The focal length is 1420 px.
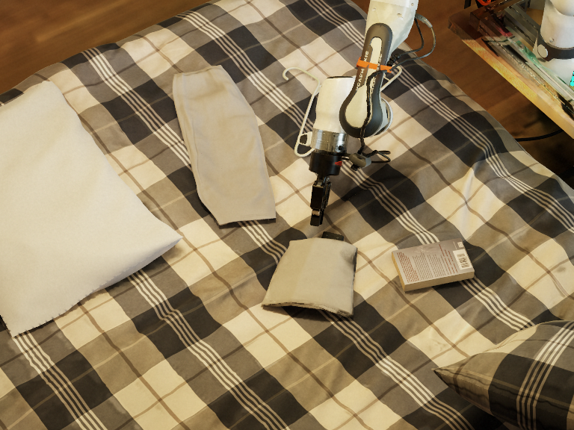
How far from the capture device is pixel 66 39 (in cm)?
480.1

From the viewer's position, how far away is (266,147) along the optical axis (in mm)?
3613

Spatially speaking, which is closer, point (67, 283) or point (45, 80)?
point (67, 283)

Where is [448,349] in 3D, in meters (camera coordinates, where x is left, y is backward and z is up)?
(-0.368, -3.229, -0.307)

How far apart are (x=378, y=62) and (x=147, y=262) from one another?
2.346 ft

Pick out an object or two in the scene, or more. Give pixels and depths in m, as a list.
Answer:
- thick rectangular block [418,274]: 3.325 m
- white plastic hanger [315,92]: 3.718 m
- small folded gray cloth [308,286]: 3.281 m
- long folded gray cloth [219,136]: 3.613 m

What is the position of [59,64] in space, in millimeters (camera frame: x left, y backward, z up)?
(606, -3779, 401)

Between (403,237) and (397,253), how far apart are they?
2.65 inches

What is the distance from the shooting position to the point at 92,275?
3265 mm

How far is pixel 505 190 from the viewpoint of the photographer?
3.533 m

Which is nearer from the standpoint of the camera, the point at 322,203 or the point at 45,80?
the point at 322,203

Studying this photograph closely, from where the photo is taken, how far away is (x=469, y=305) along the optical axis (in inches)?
130.55

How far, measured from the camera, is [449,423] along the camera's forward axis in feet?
10.062

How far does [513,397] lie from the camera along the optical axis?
2875 mm

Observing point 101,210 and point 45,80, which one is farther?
point 45,80

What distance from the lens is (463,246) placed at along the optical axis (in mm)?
3379

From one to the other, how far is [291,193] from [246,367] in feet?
1.764

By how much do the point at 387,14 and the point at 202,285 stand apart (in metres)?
0.762
